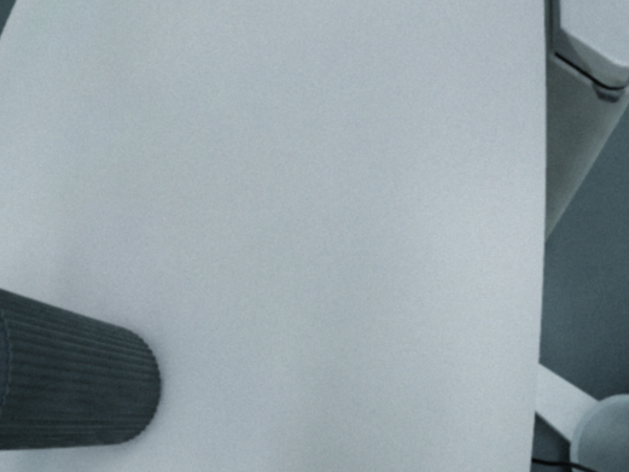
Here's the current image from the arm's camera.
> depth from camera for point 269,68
51.0 cm.
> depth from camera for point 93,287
48.3 cm.
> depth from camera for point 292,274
45.0 cm.
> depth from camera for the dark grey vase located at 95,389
35.0 cm.
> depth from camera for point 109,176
51.1 cm.
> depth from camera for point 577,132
63.7 cm.
